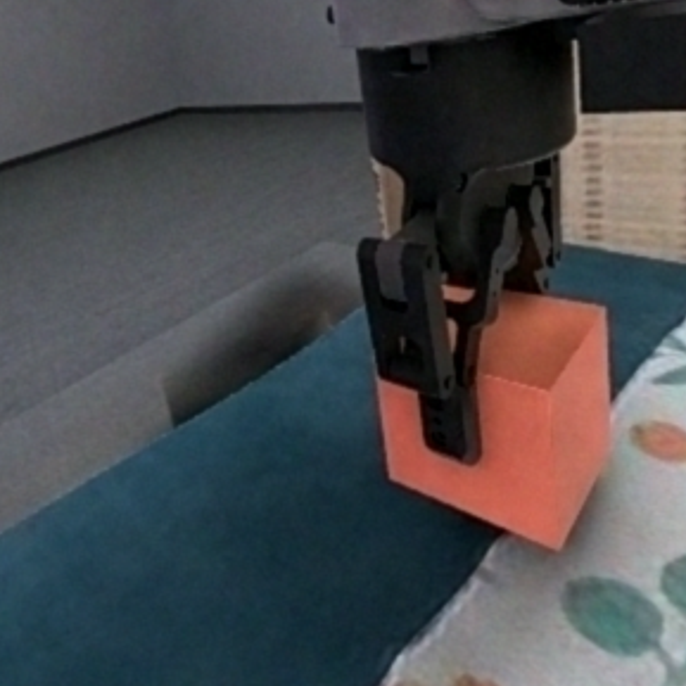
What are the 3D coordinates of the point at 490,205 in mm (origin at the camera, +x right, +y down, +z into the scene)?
(53, -56, 258)

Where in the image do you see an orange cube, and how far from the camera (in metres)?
(532, 338), 0.291 metres

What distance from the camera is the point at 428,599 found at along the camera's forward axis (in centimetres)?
30.3

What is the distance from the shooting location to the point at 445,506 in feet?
1.128

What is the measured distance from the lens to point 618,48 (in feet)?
0.588

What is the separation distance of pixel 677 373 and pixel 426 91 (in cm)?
26.7

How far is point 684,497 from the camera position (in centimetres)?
34.6

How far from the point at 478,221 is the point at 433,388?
64 millimetres

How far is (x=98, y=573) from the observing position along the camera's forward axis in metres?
0.312

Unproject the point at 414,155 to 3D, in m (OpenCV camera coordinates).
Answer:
(0.024, -0.070, 0.234)

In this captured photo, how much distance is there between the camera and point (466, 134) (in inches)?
8.79

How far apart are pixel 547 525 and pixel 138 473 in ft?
0.664

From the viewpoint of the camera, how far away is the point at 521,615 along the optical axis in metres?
0.296

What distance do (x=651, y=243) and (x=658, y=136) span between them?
92 mm

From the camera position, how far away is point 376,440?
1.263 ft
